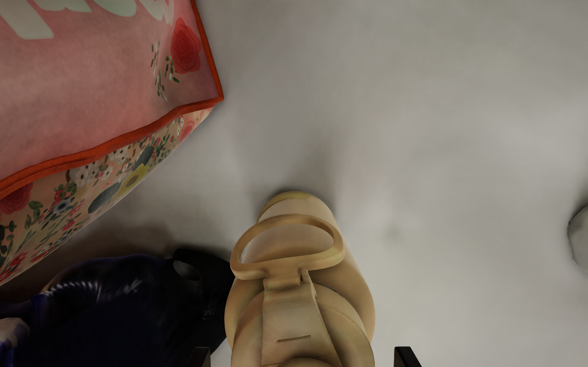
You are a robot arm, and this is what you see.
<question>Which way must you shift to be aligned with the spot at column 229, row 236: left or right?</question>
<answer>left</answer>
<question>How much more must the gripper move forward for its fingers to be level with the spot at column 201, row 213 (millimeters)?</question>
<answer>221 mm</answer>
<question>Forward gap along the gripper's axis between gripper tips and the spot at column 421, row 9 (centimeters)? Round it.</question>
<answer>22 cm</answer>
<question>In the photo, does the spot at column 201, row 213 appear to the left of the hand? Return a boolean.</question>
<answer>true</answer>
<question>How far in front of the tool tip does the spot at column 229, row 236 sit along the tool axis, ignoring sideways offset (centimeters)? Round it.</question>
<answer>22 cm</answer>
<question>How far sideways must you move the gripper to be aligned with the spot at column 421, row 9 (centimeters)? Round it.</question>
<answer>right: 13 cm</answer>
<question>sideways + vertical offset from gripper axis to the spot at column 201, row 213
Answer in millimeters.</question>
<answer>left: 111 mm / up: 23 mm</answer>
